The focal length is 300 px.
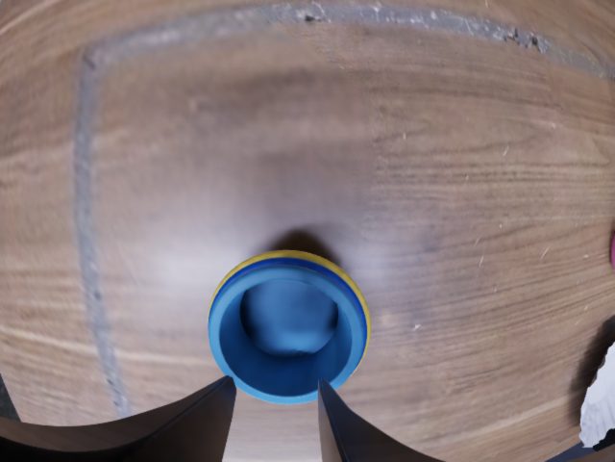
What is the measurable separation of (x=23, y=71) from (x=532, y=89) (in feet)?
1.528

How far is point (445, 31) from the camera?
0.178 metres

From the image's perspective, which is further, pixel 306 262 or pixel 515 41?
pixel 515 41

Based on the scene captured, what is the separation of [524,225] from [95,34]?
382mm

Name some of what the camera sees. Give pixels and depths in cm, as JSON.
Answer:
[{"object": "light blue cup", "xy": [264, 317], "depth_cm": 17.9}]

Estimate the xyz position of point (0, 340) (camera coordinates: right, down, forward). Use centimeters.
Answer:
(-34.7, 12.3, 20.0)

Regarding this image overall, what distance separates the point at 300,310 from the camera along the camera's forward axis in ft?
0.586

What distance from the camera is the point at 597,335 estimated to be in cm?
20.5

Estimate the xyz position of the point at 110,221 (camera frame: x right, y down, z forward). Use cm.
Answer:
(-14.3, -0.7, 18.9)

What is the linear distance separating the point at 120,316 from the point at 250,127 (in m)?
0.170

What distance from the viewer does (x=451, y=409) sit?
20.7 cm

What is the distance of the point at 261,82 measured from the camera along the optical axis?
182mm

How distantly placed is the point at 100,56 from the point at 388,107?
0.751ft

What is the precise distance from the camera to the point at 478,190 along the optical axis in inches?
7.46

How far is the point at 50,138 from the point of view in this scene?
0.182 m

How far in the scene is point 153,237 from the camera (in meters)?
0.191

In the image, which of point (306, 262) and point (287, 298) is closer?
point (306, 262)

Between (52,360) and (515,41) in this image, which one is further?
(52,360)
